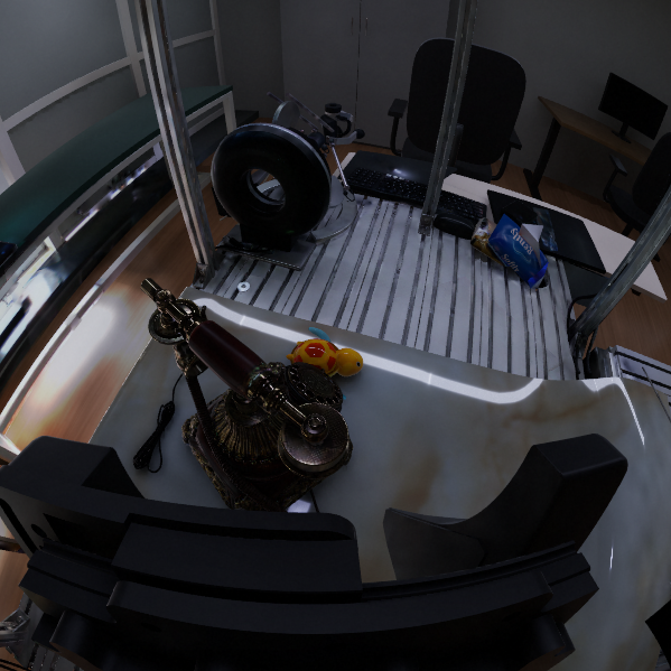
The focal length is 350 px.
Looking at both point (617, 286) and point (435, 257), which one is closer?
point (617, 286)

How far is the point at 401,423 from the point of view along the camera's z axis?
499mm

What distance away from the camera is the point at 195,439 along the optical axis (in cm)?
41.8

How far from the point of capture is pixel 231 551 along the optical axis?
34 mm

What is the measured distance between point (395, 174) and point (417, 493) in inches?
33.69

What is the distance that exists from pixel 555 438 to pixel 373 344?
350mm

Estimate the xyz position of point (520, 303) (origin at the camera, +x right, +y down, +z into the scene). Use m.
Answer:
(0.386, -0.065, 0.654)

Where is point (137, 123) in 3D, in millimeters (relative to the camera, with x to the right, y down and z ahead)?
(-905, -993, 1221)

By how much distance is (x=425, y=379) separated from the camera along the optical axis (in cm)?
54.4

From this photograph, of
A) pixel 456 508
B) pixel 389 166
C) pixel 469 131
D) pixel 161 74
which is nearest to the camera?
pixel 161 74

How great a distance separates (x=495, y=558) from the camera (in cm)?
5.9

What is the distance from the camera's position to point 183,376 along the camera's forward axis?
521mm

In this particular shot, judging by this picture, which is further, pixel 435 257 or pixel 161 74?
pixel 435 257

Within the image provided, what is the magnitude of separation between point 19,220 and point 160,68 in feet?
3.245

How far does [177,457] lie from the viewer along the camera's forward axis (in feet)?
1.461

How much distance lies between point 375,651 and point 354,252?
2.334 feet

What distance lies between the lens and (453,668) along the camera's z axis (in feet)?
0.094
